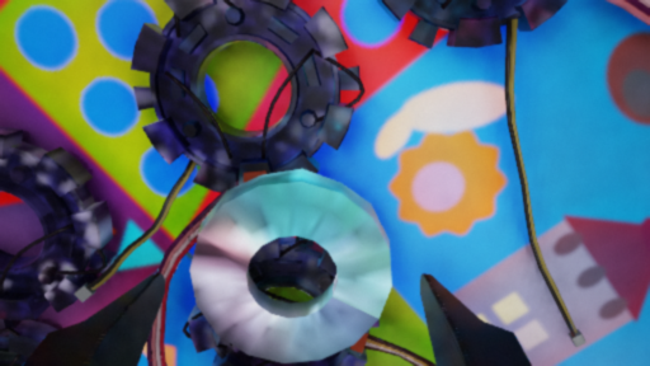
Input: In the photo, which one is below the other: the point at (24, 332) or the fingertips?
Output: the point at (24, 332)
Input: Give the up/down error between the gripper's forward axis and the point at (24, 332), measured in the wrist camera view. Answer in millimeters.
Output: down 30mm
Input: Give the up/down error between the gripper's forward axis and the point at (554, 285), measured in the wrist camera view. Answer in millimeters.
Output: down 13mm
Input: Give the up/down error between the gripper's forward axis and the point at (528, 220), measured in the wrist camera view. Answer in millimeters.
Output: up 11mm
